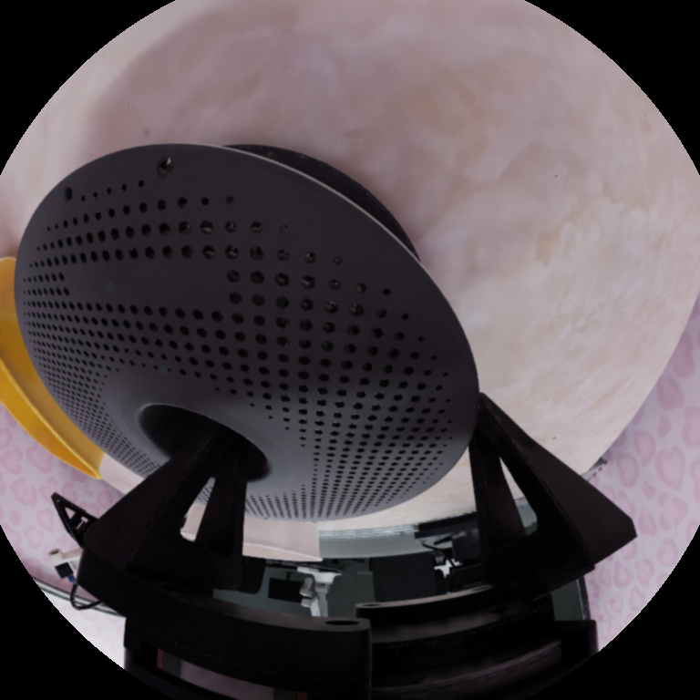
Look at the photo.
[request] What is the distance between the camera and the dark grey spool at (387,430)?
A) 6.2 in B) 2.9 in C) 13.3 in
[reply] B
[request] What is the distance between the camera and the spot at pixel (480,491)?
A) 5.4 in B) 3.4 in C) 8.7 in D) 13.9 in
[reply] B
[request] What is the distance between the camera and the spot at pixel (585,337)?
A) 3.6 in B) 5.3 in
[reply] B
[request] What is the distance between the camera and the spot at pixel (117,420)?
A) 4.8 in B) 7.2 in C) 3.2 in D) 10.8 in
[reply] C
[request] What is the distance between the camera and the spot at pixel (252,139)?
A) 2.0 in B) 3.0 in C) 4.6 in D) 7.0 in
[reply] B
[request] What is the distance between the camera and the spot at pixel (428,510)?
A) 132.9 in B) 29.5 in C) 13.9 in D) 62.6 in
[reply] C
